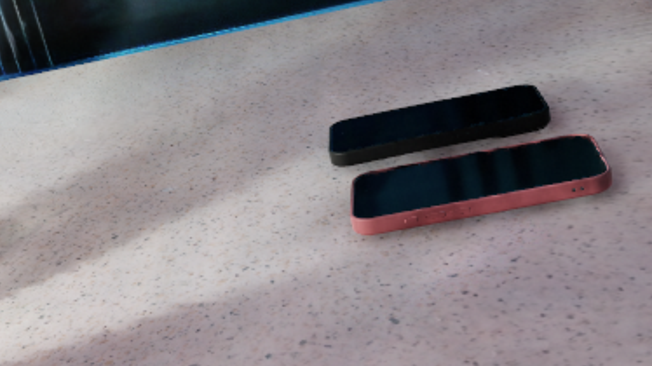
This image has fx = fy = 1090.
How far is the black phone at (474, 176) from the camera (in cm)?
63.5
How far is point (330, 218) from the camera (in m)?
0.65
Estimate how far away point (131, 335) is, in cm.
55.6
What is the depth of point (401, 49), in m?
0.98
